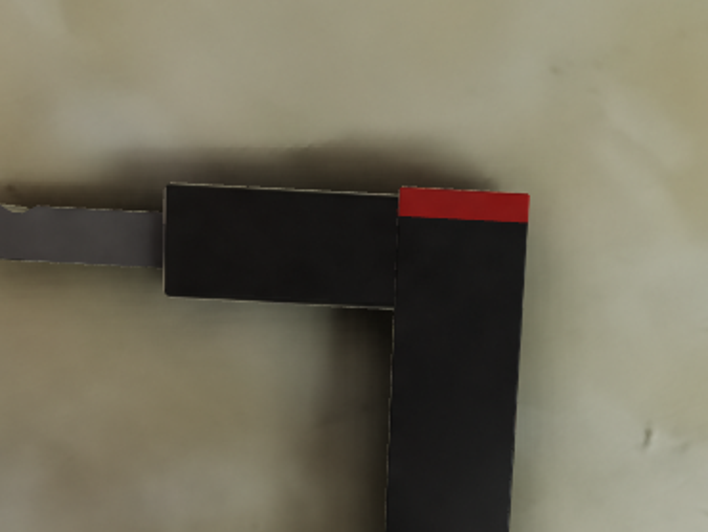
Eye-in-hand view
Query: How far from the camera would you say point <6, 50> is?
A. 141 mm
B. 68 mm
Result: A
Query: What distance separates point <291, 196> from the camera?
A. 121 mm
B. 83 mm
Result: A
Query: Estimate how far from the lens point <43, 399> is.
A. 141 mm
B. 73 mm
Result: A
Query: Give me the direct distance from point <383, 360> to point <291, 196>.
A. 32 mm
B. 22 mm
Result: A
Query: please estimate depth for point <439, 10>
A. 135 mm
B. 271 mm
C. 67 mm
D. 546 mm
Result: A
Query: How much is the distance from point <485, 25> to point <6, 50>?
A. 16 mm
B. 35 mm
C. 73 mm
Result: C
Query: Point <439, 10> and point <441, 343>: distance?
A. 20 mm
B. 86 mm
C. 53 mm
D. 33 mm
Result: C
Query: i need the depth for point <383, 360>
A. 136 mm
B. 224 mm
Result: A
